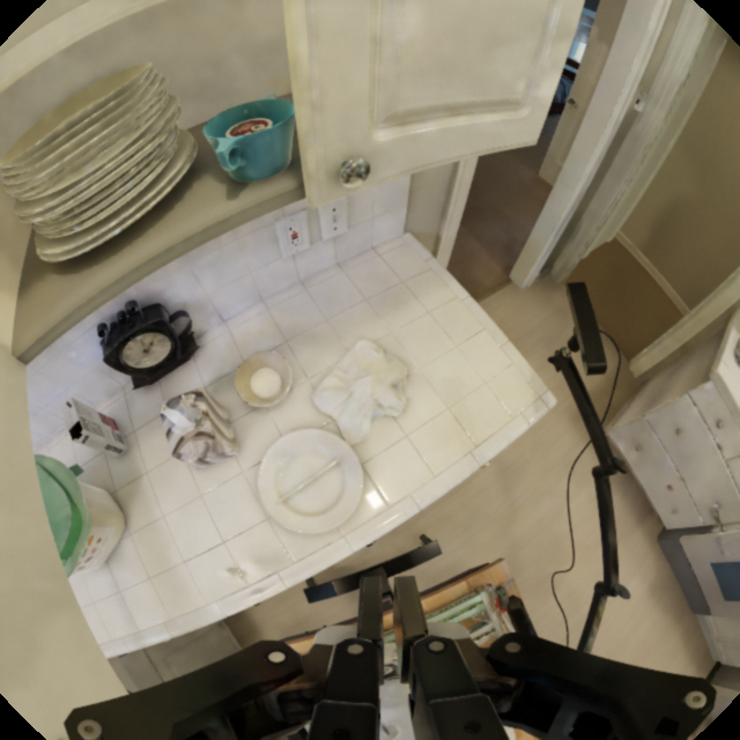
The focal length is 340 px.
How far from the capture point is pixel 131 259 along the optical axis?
26.0cm

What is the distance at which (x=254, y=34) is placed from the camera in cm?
29.7

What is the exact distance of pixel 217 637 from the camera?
1.000 metres

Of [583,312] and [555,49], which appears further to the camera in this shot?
[583,312]

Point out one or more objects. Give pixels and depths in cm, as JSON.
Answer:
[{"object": "black clock", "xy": [142, 348], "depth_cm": 62.5}, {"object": "white plate", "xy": [288, 466], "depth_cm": 65.5}]

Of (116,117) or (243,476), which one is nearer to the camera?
(116,117)

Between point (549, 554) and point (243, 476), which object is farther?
point (549, 554)

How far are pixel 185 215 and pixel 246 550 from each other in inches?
23.92

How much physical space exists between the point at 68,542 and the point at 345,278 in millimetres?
876

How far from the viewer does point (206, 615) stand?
1.699ft

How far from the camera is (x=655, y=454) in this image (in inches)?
49.01

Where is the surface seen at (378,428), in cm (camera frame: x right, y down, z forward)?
(1.8, 12.2, 70.0)

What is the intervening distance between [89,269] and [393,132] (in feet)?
1.111

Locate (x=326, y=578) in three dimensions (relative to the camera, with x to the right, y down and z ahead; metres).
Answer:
(-0.199, 0.957, 1.342)

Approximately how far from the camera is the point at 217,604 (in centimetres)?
53.4

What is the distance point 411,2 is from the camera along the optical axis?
5.80 inches

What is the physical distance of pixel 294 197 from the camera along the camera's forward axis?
306 mm

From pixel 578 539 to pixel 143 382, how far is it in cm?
198.5
